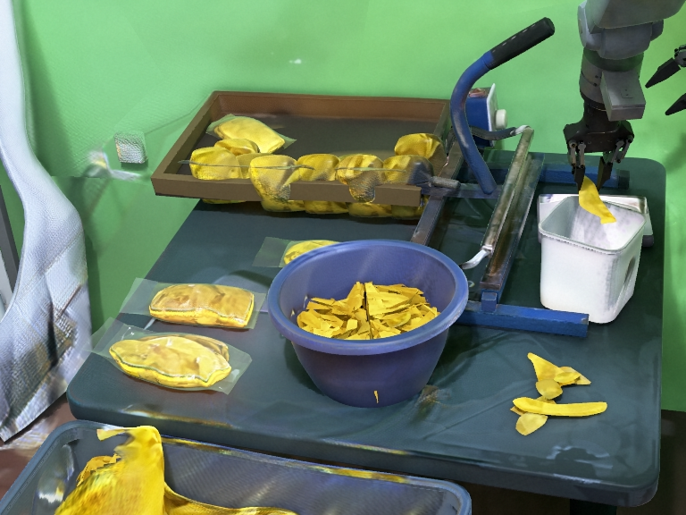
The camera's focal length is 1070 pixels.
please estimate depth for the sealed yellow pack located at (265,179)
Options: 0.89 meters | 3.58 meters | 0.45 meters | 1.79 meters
1.79 meters
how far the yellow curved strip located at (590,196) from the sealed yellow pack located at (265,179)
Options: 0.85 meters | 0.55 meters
0.55 meters
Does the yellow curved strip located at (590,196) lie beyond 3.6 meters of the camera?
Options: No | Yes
No
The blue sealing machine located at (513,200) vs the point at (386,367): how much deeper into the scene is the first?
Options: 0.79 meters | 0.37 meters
0.37 meters
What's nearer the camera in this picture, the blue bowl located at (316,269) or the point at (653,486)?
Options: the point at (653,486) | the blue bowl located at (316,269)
the point at (653,486)
